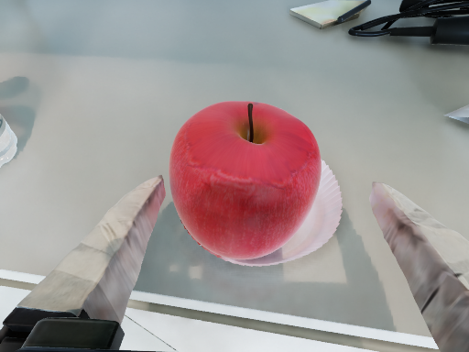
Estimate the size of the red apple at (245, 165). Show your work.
Real span ≈ 7.7 cm
Opposite edges: (245, 100), (245, 259)
Span in pixels = 259 − 100 = 159 px
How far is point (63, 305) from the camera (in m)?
0.064
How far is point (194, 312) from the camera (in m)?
0.180
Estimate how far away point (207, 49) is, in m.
0.334
